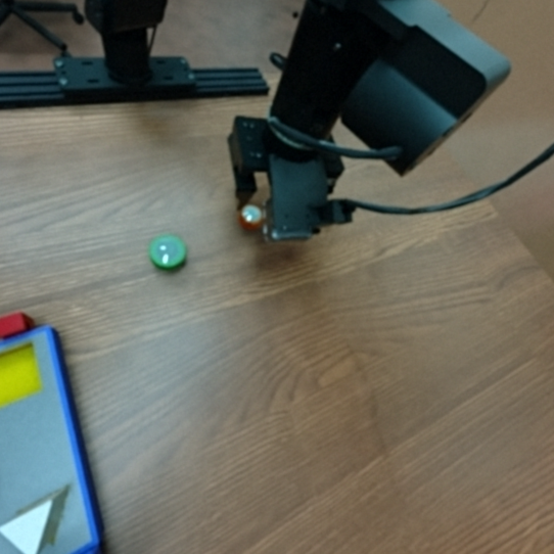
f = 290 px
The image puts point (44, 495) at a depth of 215 millimetres.
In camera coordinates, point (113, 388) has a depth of 278 millimetres.
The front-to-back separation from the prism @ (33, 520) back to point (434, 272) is 304 millimetres.
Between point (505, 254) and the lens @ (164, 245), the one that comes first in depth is the lens @ (164, 245).
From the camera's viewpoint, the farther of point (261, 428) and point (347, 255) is point (347, 255).
